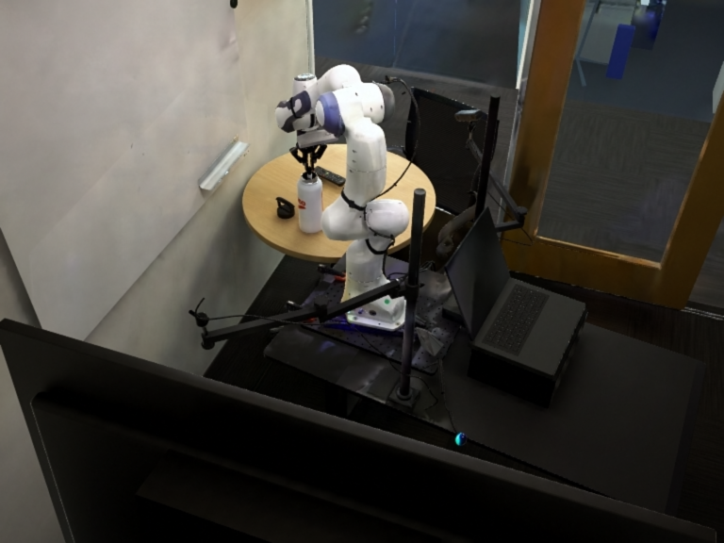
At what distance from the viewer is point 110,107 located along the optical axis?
2.009 meters

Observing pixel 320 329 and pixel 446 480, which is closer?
pixel 446 480

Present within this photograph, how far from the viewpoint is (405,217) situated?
82.03 inches

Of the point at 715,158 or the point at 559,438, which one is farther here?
the point at 715,158

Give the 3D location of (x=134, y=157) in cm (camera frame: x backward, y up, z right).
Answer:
(-216.8, 33.7, -67.6)

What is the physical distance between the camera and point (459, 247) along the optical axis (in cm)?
202.3

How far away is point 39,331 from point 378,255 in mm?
1242

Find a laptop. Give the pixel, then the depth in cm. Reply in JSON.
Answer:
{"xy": [522, 327], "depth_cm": 212.8}

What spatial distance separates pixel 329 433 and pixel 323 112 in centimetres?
118.8

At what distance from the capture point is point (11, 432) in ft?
6.437

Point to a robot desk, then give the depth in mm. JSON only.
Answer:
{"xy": [566, 431], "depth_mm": 2021}

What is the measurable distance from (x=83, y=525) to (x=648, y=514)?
87.4cm

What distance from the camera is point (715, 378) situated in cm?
307.6

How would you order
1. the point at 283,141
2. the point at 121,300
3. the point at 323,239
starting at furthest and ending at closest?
the point at 283,141 > the point at 323,239 > the point at 121,300

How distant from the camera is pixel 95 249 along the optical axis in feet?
6.859

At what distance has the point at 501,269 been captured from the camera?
2.244 metres

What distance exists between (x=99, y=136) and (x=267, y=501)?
4.560ft

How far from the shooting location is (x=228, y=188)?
286.1cm

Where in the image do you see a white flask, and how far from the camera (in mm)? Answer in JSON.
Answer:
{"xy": [311, 210], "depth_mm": 2651}

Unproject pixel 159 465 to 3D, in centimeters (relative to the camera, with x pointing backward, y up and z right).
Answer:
(-96.0, -25.5, -26.6)
